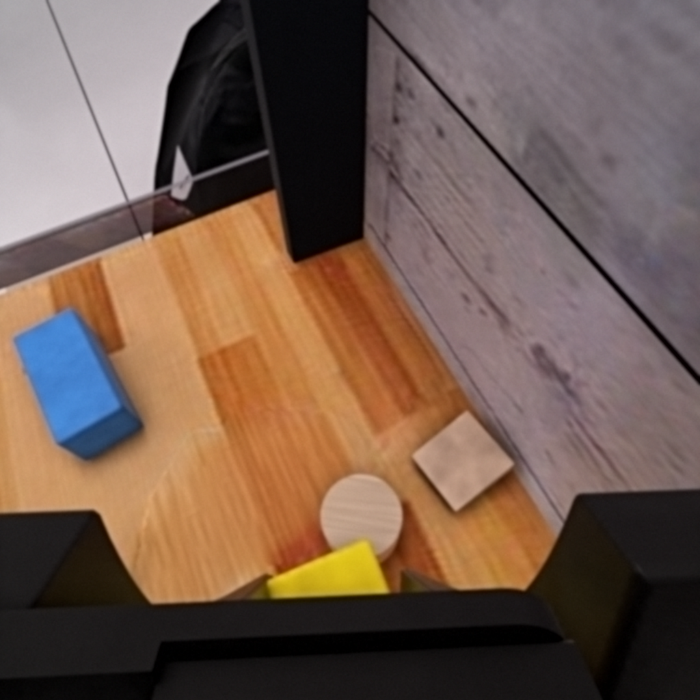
am i right that the beige block seen at (468, 475) is further from camera than the surface at (126, 360)
Write 1 for yes and 0 for no.
Answer: 0
am i right that the surface at (684, 191) is further from camera than the blue rectangular block seen at (104, 409)
Write 1 for yes and 0 for no.
Answer: 0
am i right that the surface at (129, 349) is further from camera than the surface at (519, 307)
Write 1 for yes and 0 for no.
Answer: 1
am i right that the surface at (689, 411) is further from camera than the surface at (154, 376)
Write 1 for yes and 0 for no.
Answer: 0
